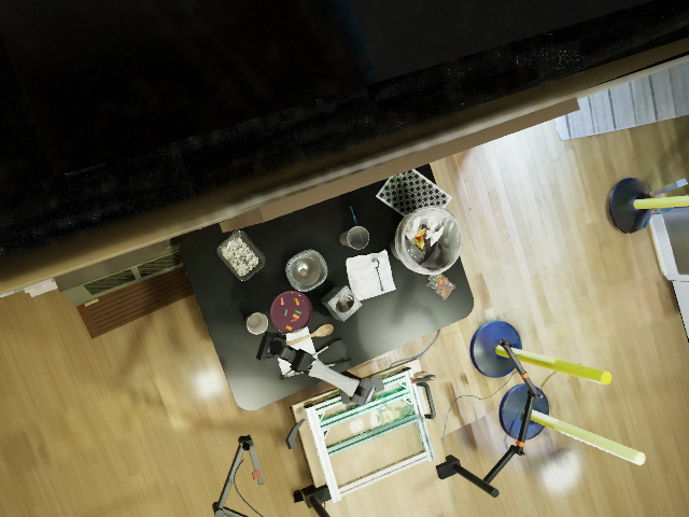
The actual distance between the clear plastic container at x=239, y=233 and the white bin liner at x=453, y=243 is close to 0.91 metres.
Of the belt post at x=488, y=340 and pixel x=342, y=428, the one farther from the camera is the belt post at x=488, y=340.
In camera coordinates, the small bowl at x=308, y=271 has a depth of 2.83 metres.
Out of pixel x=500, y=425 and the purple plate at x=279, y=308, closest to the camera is the purple plate at x=279, y=308.
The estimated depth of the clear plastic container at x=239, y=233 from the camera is 2.69 metres.
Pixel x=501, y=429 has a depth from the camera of 3.97 metres.
